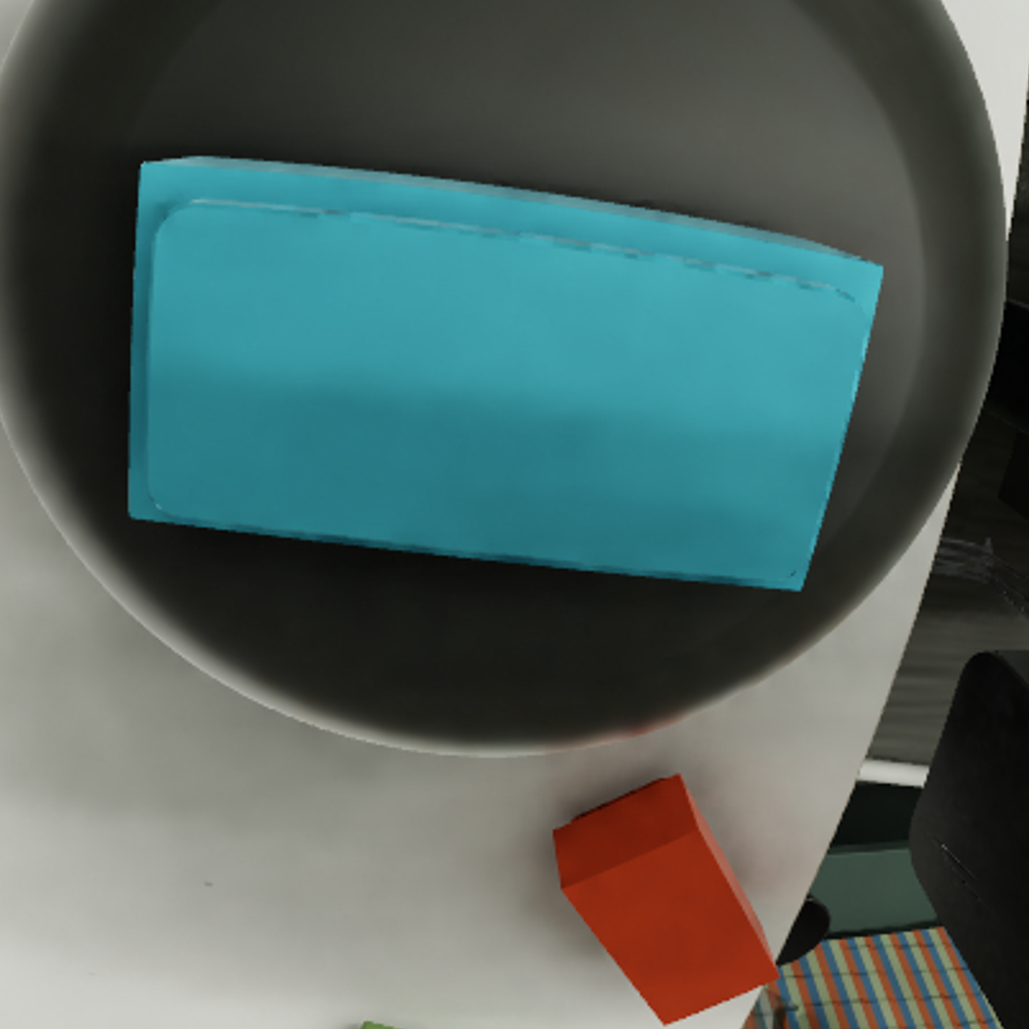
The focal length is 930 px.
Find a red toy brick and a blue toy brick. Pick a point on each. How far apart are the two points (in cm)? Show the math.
Red toy brick: pixel (656, 879), depth ≈ 18.0 cm
Blue toy brick: pixel (344, 323), depth ≈ 7.1 cm
Offset across the image ≈ 11.3 cm
Depth offset = 18.0 − 7.1 = 10.9 cm
Total distance = √(offset across the image² + depth offset²) = √(11.3² + 10.9²) = 15.7 cm
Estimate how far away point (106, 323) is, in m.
0.095
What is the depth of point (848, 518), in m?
0.102
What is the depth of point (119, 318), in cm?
9.5
